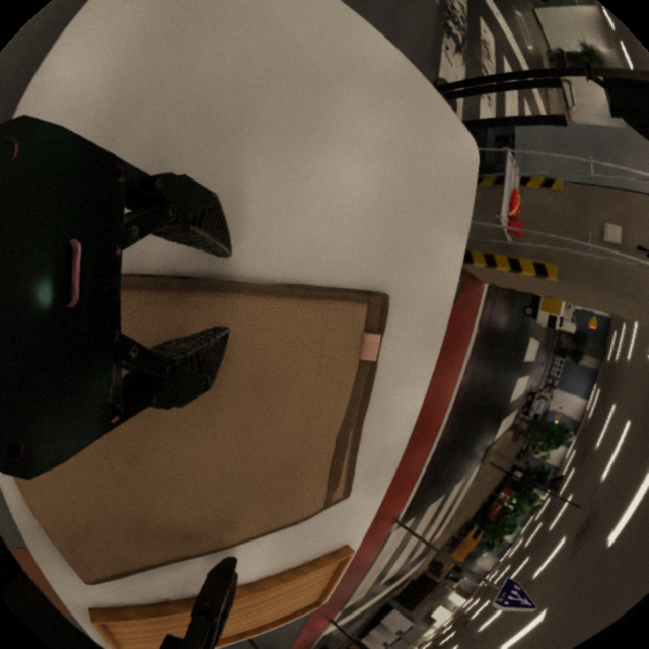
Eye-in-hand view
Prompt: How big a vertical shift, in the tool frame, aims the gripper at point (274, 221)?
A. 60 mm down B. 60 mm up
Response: B

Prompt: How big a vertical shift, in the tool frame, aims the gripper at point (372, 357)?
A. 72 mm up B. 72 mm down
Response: B

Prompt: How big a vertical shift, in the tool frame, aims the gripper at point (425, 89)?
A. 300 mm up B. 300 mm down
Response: A

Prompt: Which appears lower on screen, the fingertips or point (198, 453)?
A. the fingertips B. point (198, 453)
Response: B

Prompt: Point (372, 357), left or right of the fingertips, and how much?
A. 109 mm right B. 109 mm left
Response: A

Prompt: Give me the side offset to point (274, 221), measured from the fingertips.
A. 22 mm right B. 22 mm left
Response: A

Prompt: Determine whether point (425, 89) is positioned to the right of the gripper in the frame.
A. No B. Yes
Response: B

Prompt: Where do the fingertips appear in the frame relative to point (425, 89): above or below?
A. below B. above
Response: A

